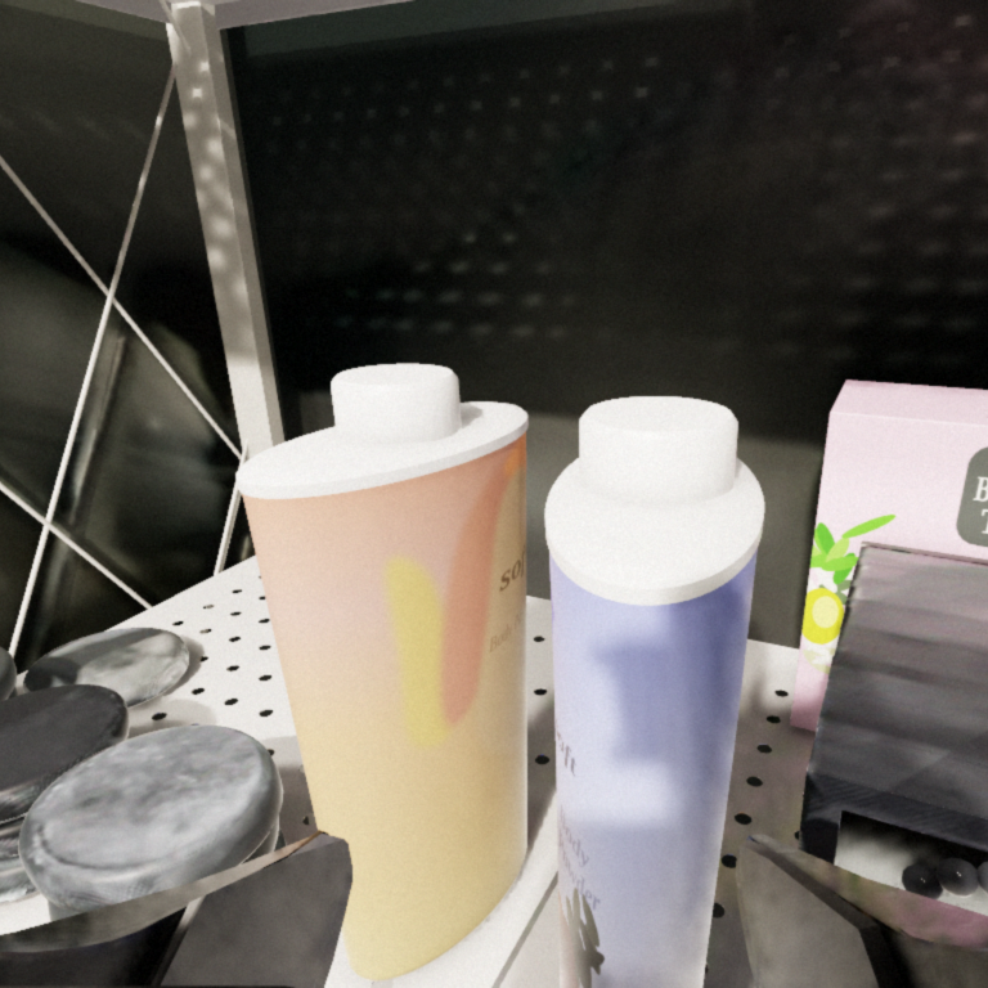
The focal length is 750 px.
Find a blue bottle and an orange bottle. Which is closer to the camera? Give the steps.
Blue bottle: at (674, 553), depth ≈ 14.8 cm
Orange bottle: at (381, 522), depth ≈ 20.9 cm
Depths: 14.8 < 20.9
Answer: blue bottle
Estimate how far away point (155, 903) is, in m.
0.087
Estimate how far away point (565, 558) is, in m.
0.153
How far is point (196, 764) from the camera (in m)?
0.292
